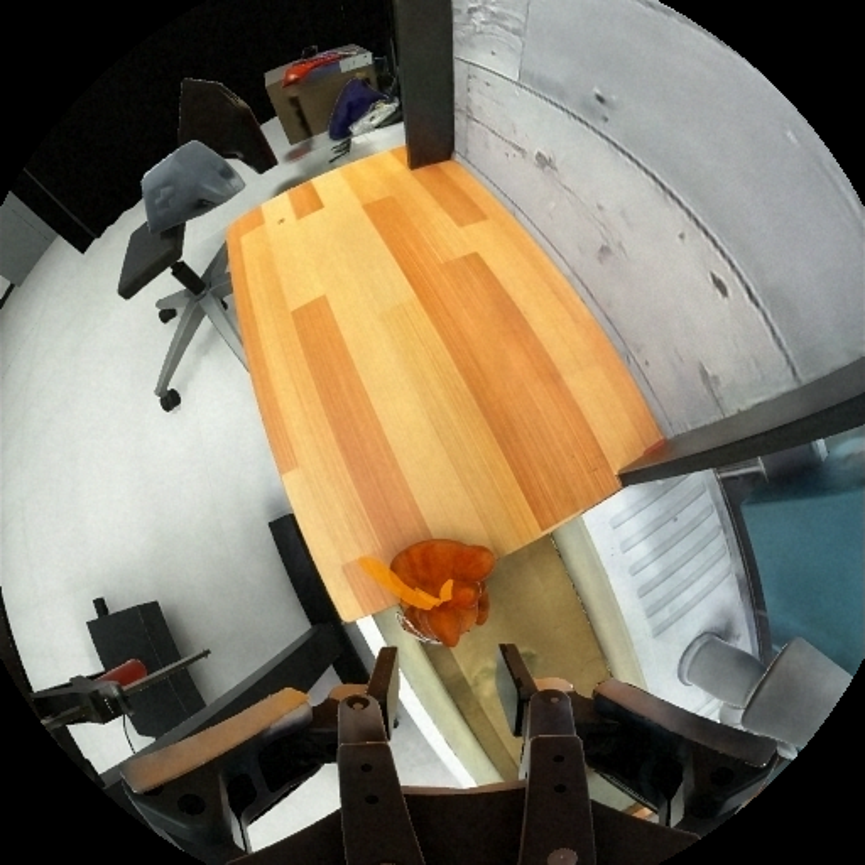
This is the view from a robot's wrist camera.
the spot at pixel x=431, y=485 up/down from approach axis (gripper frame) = Up: 7.6 cm.
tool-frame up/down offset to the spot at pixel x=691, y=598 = Down: 1.5 cm.
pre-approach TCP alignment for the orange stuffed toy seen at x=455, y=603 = Right: 0.6 cm, then up: 1.3 cm.
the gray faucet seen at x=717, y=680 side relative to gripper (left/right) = Right.
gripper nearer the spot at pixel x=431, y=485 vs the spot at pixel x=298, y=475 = The spot at pixel x=431, y=485.
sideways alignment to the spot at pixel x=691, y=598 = Right: 18.1 cm.
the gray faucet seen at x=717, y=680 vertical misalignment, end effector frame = Down: 6.3 cm.
